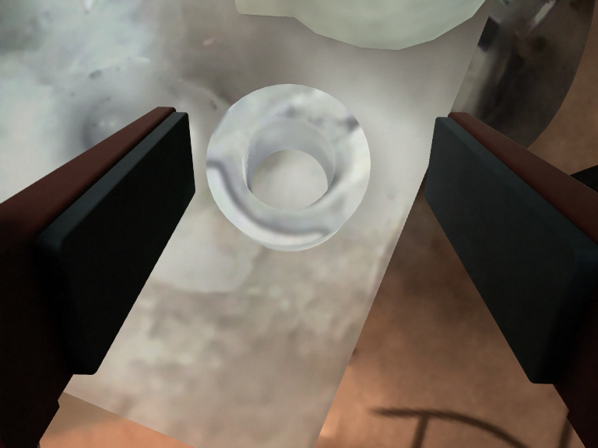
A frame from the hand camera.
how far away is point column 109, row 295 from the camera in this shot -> 6.1cm
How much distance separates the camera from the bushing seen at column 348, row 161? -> 10.5cm
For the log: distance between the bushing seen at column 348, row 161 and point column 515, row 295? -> 5.3cm
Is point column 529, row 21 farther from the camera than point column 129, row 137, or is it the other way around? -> point column 529, row 21
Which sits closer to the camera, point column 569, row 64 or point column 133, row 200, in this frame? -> point column 133, row 200
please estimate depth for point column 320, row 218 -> 10.4cm
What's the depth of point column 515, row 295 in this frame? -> 6.2cm
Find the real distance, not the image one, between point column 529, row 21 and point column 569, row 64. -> 5.6cm
